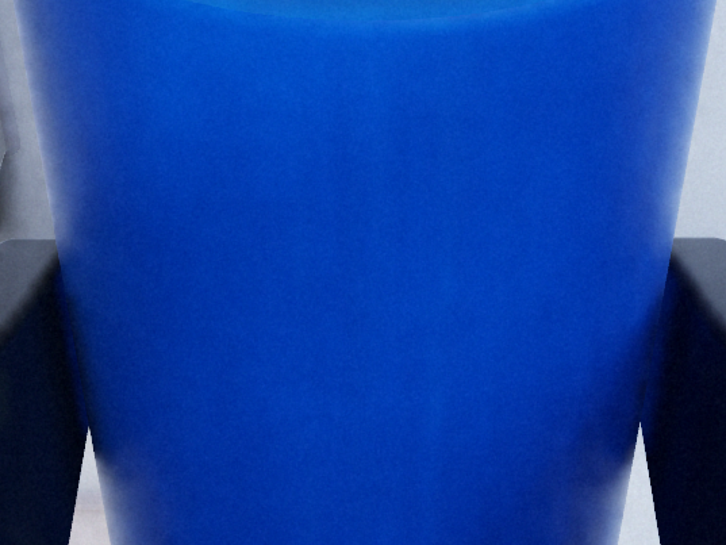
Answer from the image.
(1) What's the camera depth reading for the point at (261, 322)? Reply in plain English.
Solution: Its depth is about 6.1 centimeters.
(2) So how far away from us is the point at (96, 538) in this picture? Reply in plain English.
Solution: Approximately 15.7 centimeters.
(3) Looking at this photo, would you say the point at (245, 72) is nearer to the camera than the point at (680, 495)?
Solution: yes
(4) What's the camera depth reading for the point at (269, 176)? Reply in plain English.
Solution: I'd estimate 5.5 centimeters.
(5) Guess how far the point at (146, 438) is from the lens. Reply in plain English.
Solution: Looks like 7.1 centimeters.
(6) I want to know how far the point at (60, 115) is from the camera. Reply in plain English.
Solution: About 6.1 centimeters.
(7) Could you tell me how far apart the point at (680, 495) and the point at (96, 538) really are? Reply in plain English.
Solution: Around 9.8 centimeters.
(8) How far apart are the point at (269, 176) and the point at (60, 115) in real space, point to point? Reply in plain English.
Solution: Straight line: 1.1 centimeters.
